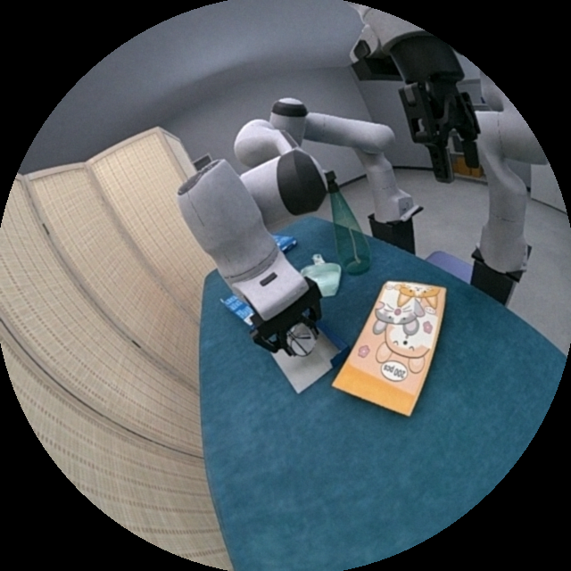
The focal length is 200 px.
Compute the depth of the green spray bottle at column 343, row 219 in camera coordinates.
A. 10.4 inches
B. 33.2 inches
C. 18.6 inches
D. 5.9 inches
C.

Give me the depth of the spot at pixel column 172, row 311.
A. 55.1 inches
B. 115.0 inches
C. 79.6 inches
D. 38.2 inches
D.

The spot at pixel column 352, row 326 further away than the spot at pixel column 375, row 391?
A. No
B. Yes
B.

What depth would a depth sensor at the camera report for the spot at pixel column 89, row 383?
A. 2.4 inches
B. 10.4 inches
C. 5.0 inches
B.

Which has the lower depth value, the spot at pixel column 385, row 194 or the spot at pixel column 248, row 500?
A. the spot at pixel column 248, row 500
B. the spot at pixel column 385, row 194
A.

